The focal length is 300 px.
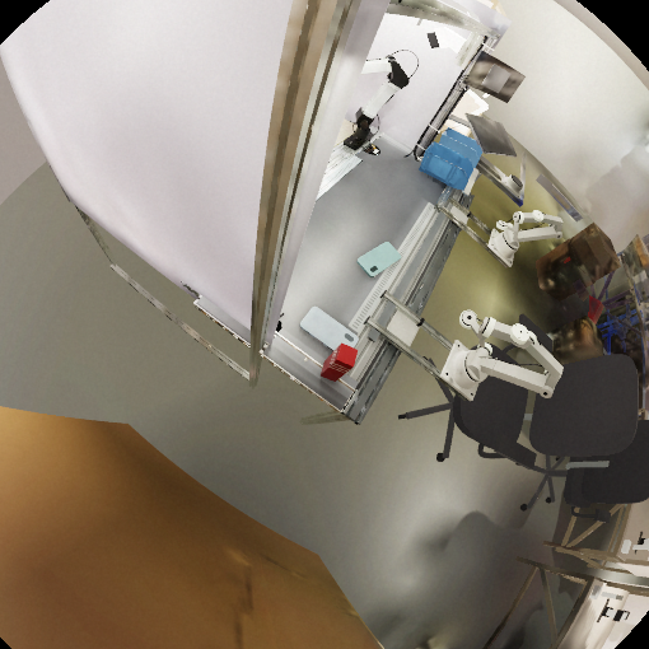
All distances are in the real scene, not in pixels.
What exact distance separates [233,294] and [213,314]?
0.169m

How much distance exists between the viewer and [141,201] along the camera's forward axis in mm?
501

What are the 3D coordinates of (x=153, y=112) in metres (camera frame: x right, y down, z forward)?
(-0.217, -0.281, 0.272)

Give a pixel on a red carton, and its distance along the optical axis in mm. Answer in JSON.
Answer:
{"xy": [330, 370], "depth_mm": 725}

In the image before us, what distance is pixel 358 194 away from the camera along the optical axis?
1.056 metres

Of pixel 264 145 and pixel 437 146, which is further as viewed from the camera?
pixel 437 146

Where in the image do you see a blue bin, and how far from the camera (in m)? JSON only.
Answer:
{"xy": [435, 160], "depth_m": 1.134}

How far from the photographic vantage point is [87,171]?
519mm

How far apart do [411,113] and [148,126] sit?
1285 mm

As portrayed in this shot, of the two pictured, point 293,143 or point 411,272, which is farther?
point 411,272

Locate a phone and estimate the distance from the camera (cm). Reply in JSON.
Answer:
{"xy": [374, 257], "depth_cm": 94.5}

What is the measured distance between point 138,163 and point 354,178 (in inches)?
34.45

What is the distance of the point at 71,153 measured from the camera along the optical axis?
0.479 metres

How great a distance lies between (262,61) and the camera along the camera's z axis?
174 mm

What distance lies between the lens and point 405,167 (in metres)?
1.210

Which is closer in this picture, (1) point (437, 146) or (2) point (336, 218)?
(2) point (336, 218)

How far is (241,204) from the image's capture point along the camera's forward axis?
35.5 centimetres

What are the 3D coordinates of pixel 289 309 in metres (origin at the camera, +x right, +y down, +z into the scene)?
(-0.097, -0.041, 0.821)

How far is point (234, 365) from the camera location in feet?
4.357

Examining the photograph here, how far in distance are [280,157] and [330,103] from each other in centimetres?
6.4
